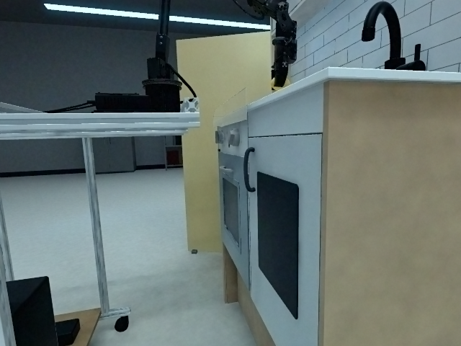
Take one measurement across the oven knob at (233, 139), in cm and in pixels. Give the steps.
True span ≈ 4.3 cm
Opposite edges: (233, 128), (233, 146)
Apparent span = 146 − 128 = 18 px
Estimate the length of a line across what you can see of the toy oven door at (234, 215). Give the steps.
True span ≈ 31.7 cm
Opposite edges: (232, 154), (236, 267)
Apparent span = √((236 − 232)² + (267 − 154)²) = 113 px
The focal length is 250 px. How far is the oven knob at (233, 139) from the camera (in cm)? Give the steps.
Depth = focal length × true span / apparent span = 250 × 4.3 / 18 = 59.7 cm
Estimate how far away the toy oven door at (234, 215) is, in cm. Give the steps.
Depth = focal length × true span / apparent span = 250 × 31.7 / 113 = 70.1 cm
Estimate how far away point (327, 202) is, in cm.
27.0
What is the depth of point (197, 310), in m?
0.90
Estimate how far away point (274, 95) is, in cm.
36.3
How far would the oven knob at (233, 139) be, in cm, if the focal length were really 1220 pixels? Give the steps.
Depth = focal length × true span / apparent span = 1220 × 4.3 / 18 = 291.4 cm
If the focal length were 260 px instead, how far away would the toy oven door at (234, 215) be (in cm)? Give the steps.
Depth = focal length × true span / apparent span = 260 × 31.7 / 113 = 72.9 cm
